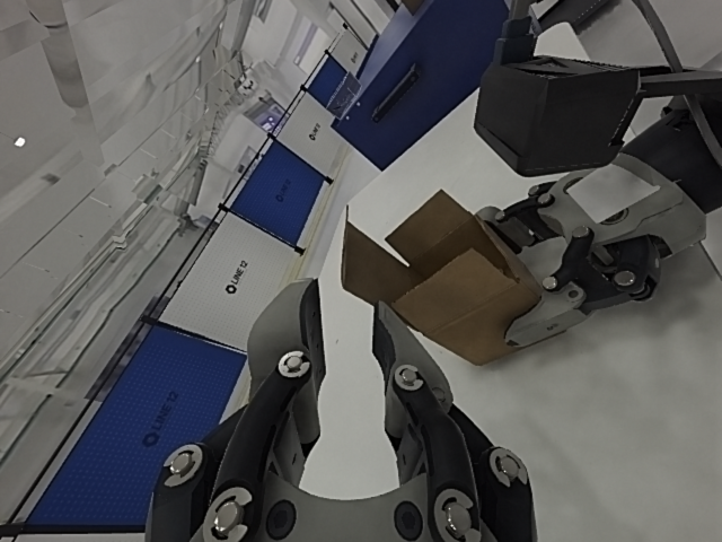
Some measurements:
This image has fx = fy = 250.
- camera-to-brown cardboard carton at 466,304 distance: 17 centimeters
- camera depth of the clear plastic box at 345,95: 65 centimeters
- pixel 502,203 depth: 30 centimeters
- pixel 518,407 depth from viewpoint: 19 centimeters
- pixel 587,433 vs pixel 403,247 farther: Pixel 403,247
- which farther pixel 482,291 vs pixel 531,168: Pixel 482,291
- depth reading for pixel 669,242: 13 centimeters
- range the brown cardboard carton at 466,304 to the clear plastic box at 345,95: 68 centimeters
